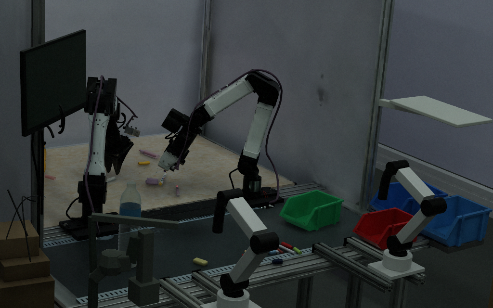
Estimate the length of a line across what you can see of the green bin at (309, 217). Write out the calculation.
Real size ≈ 19.4 cm
Opposite edges: (286, 200), (339, 220)
Size in pixels = √((339 - 286)² + (220 - 200)²) = 57 px
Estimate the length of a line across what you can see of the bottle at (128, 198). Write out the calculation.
Real size ≈ 5.8 cm
Opposite edges: (120, 198), (141, 199)
Size in pixels = √((141 - 120)² + (199 - 198)²) = 21 px
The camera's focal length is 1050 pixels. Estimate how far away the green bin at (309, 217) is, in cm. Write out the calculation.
Distance = focal length · real size / size in pixels = 1050 · 19.4 / 57 = 357.4 cm
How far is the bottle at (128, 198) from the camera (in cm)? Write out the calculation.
Distance = focal length · real size / size in pixels = 1050 · 5.8 / 21 = 290.0 cm
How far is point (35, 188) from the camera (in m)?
2.802
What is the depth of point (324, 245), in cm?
317.3
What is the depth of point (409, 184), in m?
2.920
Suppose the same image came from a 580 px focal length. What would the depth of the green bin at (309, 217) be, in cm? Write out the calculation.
Distance = focal length · real size / size in pixels = 580 · 19.4 / 57 = 197.4 cm
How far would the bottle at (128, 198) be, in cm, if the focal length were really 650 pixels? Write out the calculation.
Distance = focal length · real size / size in pixels = 650 · 5.8 / 21 = 179.5 cm
